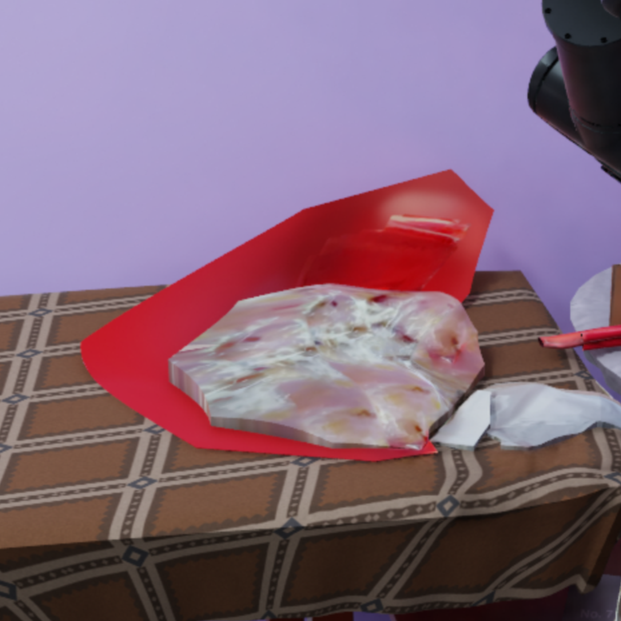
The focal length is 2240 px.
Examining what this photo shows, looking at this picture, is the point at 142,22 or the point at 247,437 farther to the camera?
the point at 142,22

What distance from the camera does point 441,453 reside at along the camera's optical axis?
205.4 centimetres

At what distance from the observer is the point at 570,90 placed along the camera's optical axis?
1.861 m

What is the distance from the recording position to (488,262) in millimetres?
2578

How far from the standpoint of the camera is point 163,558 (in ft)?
6.411

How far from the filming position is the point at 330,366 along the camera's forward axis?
2.144 metres

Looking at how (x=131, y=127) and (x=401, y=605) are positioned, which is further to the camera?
(x=131, y=127)

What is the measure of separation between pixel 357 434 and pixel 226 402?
13.7 centimetres

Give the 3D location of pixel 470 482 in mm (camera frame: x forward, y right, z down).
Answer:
(1996, 142, 153)

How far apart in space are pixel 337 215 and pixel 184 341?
0.719 ft

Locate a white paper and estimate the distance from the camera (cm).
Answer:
[477, 422], 209.8 cm

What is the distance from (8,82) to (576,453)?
0.818 meters

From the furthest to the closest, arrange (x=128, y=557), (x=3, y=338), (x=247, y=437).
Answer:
(x=3, y=338) → (x=247, y=437) → (x=128, y=557)

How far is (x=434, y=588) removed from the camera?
202.5cm

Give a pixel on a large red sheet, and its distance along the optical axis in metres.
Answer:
(399, 251), 2.392 metres

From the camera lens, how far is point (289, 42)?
2.474 metres

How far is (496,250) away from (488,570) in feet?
2.081

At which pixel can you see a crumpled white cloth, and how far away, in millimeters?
[513,407], 2118 millimeters

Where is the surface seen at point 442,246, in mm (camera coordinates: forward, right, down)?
(2414, 142, -69)

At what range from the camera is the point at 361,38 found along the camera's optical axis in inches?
97.42
